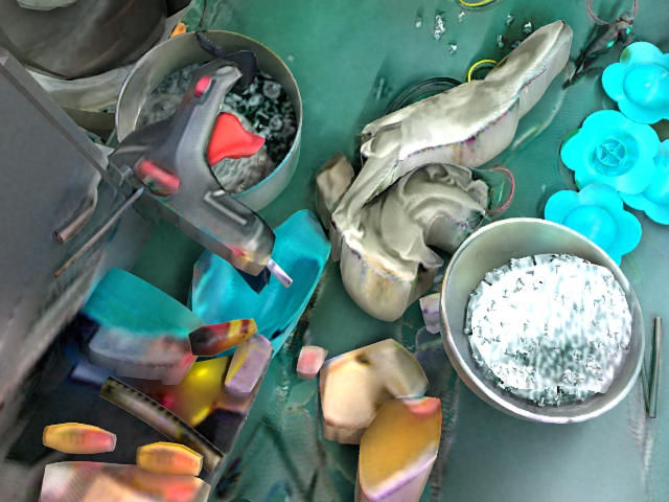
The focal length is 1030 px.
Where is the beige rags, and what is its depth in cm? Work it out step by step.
Location: (381, 248)
Opposite edges: (341, 275), (543, 26)
Size in pixels = sqrt((543 - 341)^2 + (275 - 26)^2) = 321 px
True size: about 26.9 cm
Distance = focal length * true size / size in pixels = 1030 * 26.9 / 321 = 86.3 cm
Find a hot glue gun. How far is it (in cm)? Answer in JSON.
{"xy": [166, 166], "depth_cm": 76.7}
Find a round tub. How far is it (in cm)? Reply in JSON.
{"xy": [154, 67], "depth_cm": 84.6}
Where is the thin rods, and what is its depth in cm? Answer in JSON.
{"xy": [648, 398], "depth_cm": 78.4}
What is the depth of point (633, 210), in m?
0.832
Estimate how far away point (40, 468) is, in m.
0.747
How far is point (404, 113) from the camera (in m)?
0.848
